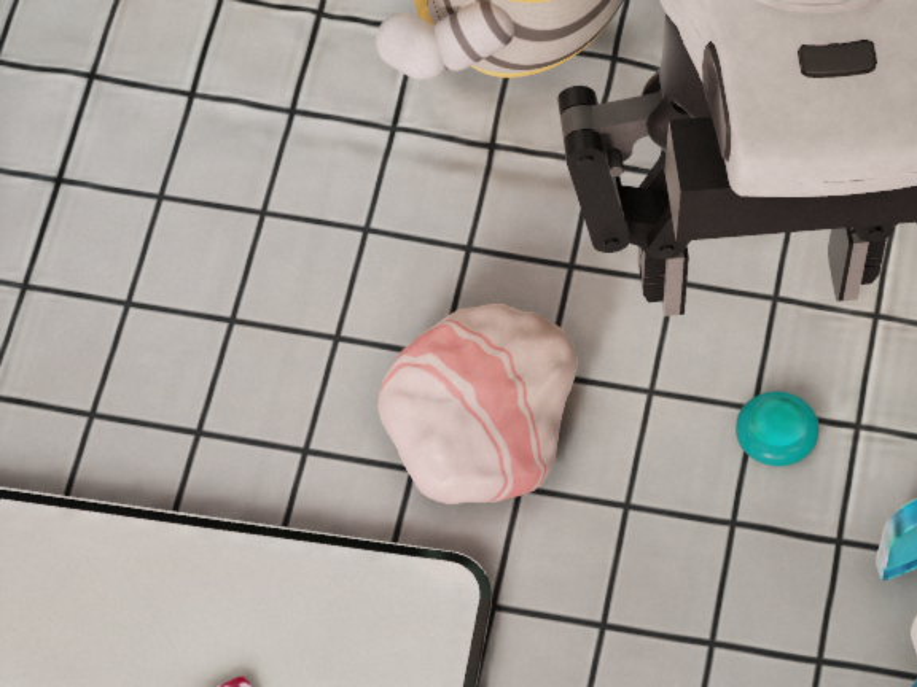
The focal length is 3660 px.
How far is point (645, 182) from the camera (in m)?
1.18
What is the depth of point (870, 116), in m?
1.01
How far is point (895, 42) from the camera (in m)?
1.02
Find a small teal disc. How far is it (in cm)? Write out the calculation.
Pixel: (793, 433)
Edges: (735, 428), (817, 428)
Size in pixels = 817 - 735 = 82 px
Real size ~ 2.9 cm
Distance from the camera = focal length * real size / size in pixels = 3660 * 2.9 / 82 = 129.4 cm
